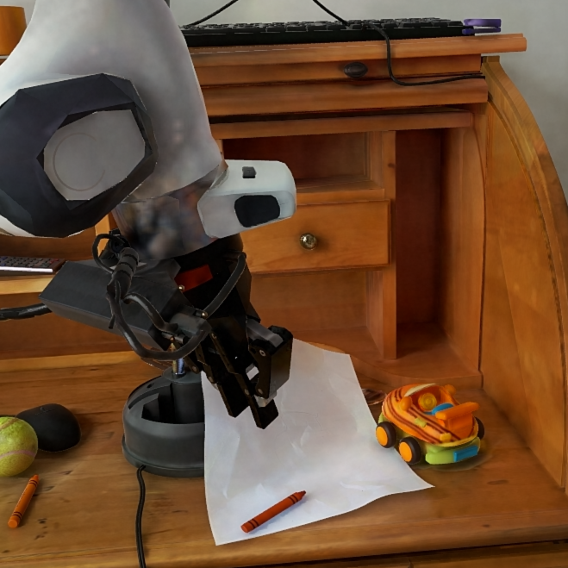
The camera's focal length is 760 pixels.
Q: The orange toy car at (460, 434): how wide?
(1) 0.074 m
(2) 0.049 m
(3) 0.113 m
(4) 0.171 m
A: (3) 0.113 m
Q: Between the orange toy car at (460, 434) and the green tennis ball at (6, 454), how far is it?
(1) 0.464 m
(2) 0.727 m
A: (1) 0.464 m
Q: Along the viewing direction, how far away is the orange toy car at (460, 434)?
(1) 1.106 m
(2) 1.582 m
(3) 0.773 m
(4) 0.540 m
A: (3) 0.773 m
